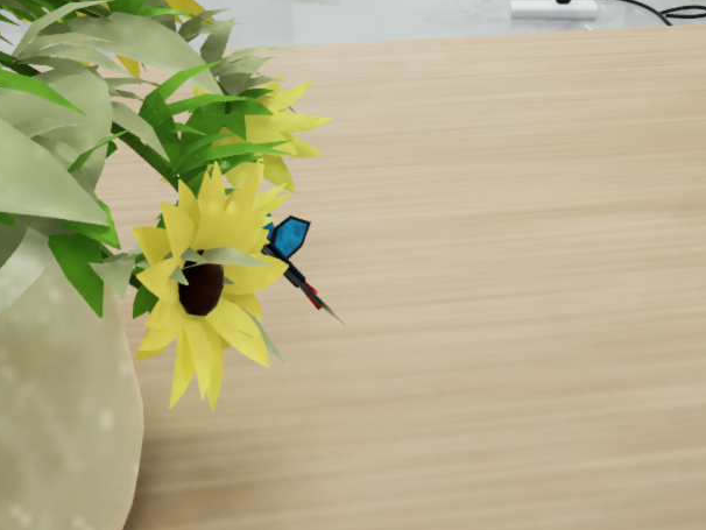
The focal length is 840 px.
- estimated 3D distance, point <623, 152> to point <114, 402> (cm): 24.3
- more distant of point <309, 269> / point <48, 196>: point <309, 269>
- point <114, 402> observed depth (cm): 17.5
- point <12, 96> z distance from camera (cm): 14.5
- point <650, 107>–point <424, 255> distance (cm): 16.6
